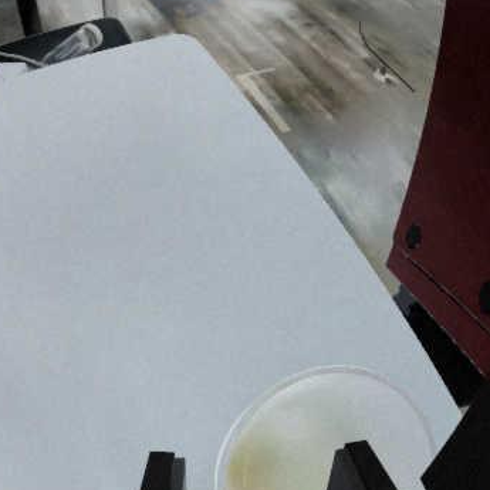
Need the left-right offset of the spot at (436, 340) wrt the fingertips.
228 millimeters right

How far is the spot at (406, 472) from the fingertips, broken down into sideways, up-down and forward-back?
84 millimeters right; 55 millimeters down; 48 millimeters forward

Along the approach direction, how far is the spot at (436, 340) past the fingertips?
250 millimeters

